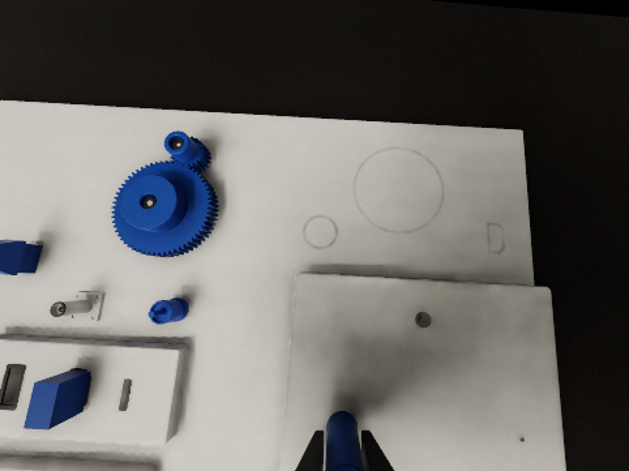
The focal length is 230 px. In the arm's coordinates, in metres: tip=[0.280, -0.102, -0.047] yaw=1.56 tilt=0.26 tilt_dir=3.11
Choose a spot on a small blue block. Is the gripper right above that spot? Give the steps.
Small blue block: pixel (25, 253)
Going straight down, the gripper lands at: (339, 412)
Offset right in the picture ~ -0.194 m
Offset up in the picture ~ 0.093 m
Picture right, in the arm's axes = (cos(yaw), sin(yaw)) = (cos(1.56), sin(1.56)) = (0.011, 1.000)
Picture up, in the arm's axes = (-sin(yaw), cos(yaw)) = (-1.000, 0.011)
Move = offset right * picture right + offset up * picture up = -0.194 * (0.011, 1.000) + 0.093 * (-1.000, 0.011) = (-0.095, -0.193) m
Target = tip + move = (0.280, -0.102) + (-0.095, -0.193) = (0.185, -0.295) m
Length of the move = sqrt((-0.095)**2 + (-0.193)**2) = 0.215 m
Lined up (within 0.02 m)? 0.215 >= 0.02, so no
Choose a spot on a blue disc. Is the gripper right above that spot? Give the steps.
Blue disc: pixel (163, 225)
Going straight down, the gripper lands at: (339, 412)
Offset right in the picture ~ -0.103 m
Offset up in the picture ~ 0.109 m
Picture right, in the arm's axes = (cos(yaw), sin(yaw)) = (cos(1.56), sin(1.56)) = (0.011, 1.000)
Picture up, in the arm's axes = (-sin(yaw), cos(yaw)) = (-1.000, 0.011)
Move = offset right * picture right + offset up * picture up = -0.103 * (0.011, 1.000) + 0.109 * (-1.000, 0.011) = (-0.110, -0.102) m
Target = tip + move = (0.280, -0.102) + (-0.110, -0.102) = (0.170, -0.204) m
Length of the move = sqrt((-0.110)**2 + (-0.102)**2) = 0.150 m
Lined up (within 0.02 m)? 0.150 >= 0.02, so no
